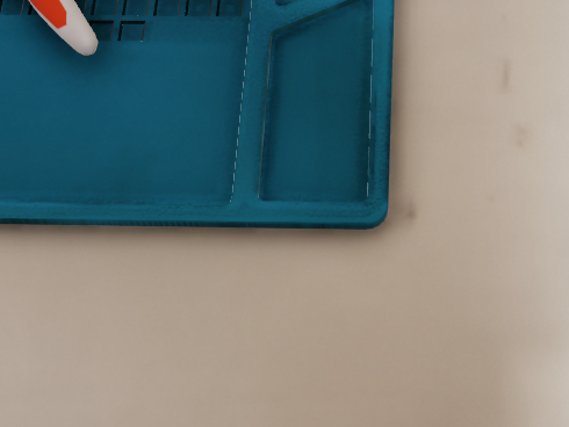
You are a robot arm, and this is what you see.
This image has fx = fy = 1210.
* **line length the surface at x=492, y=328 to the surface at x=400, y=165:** 47 mm
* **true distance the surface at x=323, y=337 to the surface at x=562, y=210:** 64 mm
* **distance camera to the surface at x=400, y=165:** 287 mm
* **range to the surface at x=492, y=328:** 264 mm
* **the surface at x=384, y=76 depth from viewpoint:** 295 mm
